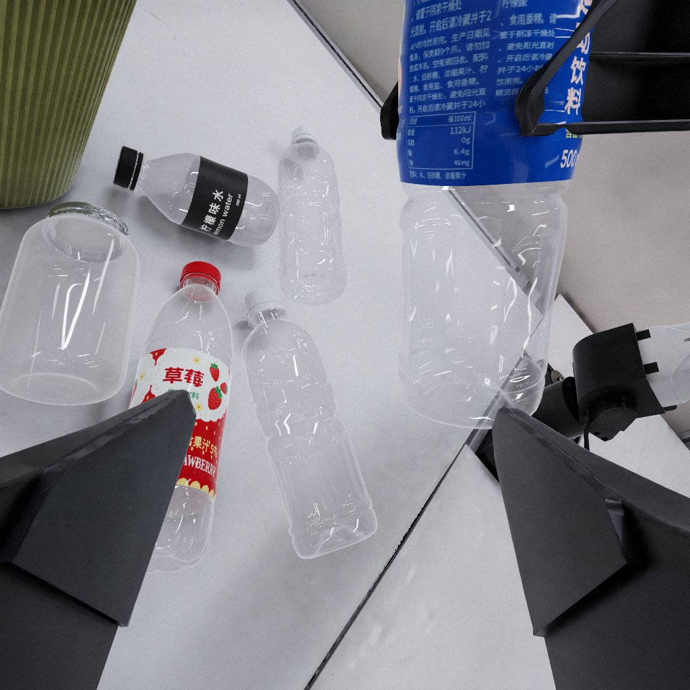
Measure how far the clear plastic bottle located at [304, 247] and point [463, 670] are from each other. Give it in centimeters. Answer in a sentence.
That's roughly 37.6 cm.
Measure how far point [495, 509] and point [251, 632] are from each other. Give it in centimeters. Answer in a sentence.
That's roughly 27.6 cm.
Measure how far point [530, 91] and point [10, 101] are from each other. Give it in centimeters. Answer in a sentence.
That's roughly 29.0 cm.
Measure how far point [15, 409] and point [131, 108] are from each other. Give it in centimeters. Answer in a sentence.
That's roughly 31.5 cm.
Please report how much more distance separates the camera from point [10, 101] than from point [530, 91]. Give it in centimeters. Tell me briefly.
13.6 cm farther.
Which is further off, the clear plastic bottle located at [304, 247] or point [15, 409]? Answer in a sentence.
The clear plastic bottle located at [304, 247] is further.
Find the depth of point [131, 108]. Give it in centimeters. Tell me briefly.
Roughly 47.7 cm.
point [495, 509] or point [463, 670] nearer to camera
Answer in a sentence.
It's point [463, 670].
